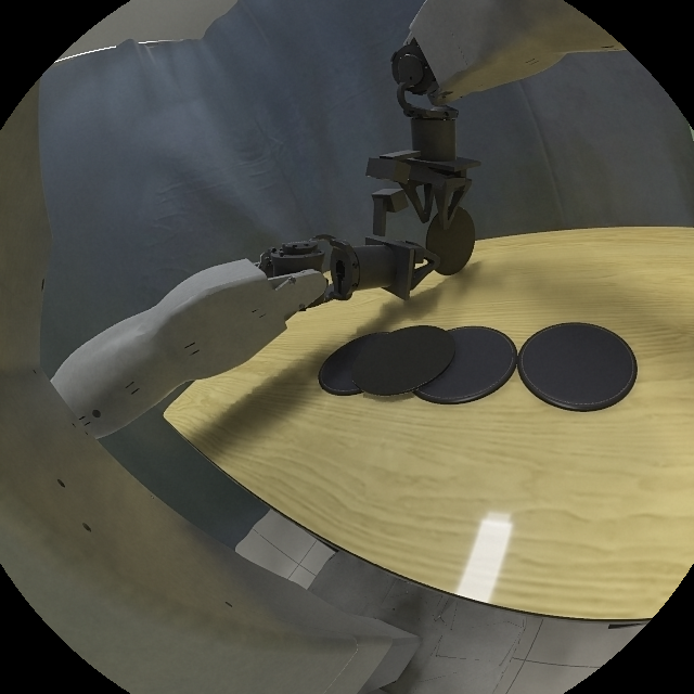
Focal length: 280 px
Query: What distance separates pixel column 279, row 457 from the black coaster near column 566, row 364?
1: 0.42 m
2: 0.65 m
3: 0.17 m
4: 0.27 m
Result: 4
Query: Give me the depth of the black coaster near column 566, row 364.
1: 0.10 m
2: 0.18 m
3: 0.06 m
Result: 2
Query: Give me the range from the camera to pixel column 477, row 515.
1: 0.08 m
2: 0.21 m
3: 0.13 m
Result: 3
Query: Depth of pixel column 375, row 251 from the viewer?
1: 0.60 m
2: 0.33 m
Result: 2
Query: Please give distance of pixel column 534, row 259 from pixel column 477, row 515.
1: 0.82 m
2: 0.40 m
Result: 2
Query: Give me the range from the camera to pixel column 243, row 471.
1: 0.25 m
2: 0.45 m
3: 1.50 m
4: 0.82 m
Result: 1
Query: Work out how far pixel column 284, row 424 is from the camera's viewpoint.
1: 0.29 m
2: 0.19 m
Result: 1
